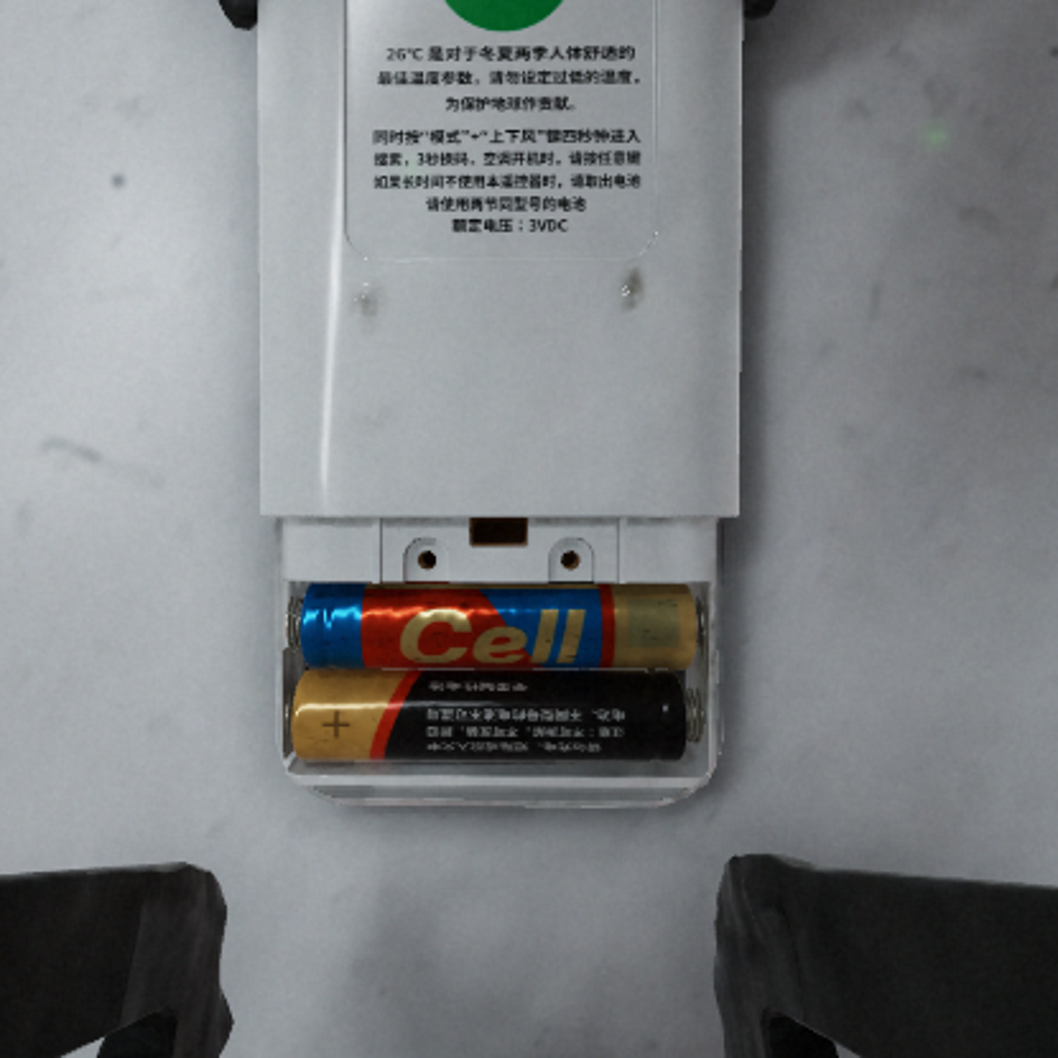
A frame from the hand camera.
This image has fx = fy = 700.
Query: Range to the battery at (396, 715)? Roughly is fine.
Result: 8cm
